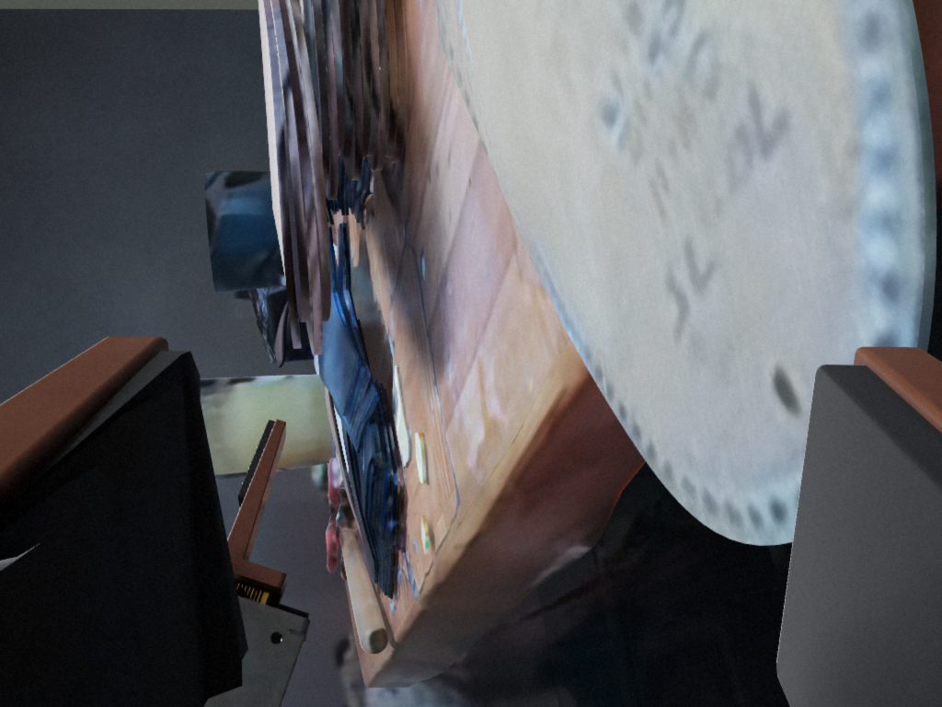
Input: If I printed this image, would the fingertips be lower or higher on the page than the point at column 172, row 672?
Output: Higher
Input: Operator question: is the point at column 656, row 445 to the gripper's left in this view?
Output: No
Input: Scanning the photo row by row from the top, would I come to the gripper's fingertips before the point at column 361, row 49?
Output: No
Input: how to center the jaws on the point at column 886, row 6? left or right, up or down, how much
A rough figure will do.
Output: Right: 4 centimeters, then up: 4 centimeters
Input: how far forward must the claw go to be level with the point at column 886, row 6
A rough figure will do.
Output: 6 centimeters
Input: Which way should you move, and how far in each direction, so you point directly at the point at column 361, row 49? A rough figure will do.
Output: Left: 7 centimeters, then up: 3 centimeters
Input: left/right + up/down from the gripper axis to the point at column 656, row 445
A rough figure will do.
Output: Right: 3 centimeters, then down: 4 centimeters
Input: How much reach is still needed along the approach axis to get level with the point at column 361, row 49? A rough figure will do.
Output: 40 centimeters
